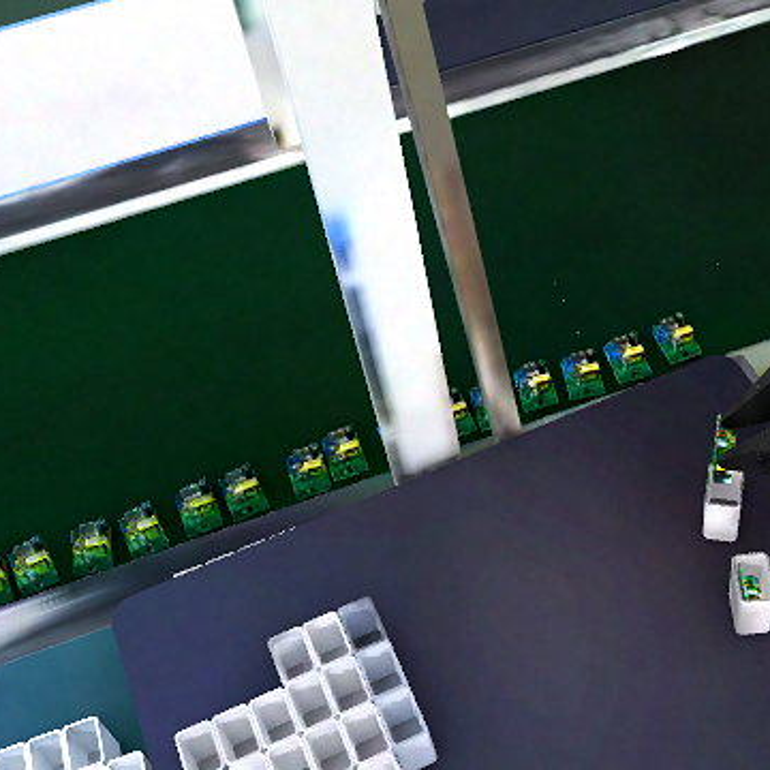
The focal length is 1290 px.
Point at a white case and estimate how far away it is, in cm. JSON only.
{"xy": [760, 619], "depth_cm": 87.9}
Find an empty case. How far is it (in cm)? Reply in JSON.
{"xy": [202, 749], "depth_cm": 85.6}
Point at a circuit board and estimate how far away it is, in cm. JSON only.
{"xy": [576, 373], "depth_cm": 111.8}
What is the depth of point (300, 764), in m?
0.851
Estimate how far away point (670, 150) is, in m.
1.300
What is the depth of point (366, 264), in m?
0.815
